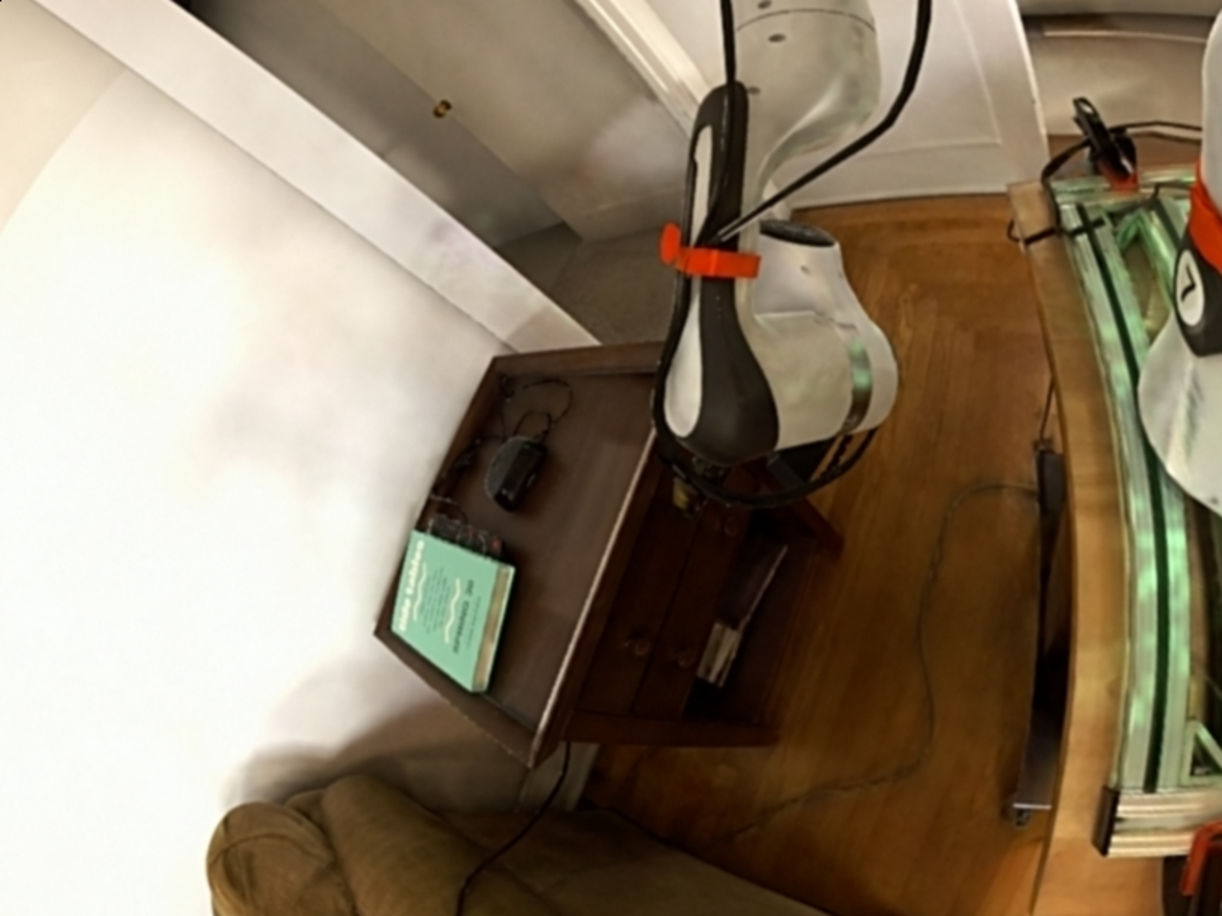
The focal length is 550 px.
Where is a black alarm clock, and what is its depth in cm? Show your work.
Position in the image: (517, 466)
Edges: (495, 501), (529, 439)
Apparent size = sqrt((529 - 495)^2 + (501 - 439)^2) = 71 px
Real size: about 9.3 cm
Distance = focal length * real size / apparent size = 550 * 9.3 / 71 = 72.0 cm
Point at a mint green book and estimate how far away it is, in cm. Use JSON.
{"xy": [449, 621], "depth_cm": 65.8}
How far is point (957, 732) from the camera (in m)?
0.81
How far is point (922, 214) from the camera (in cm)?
133.3
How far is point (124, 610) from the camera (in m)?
0.50
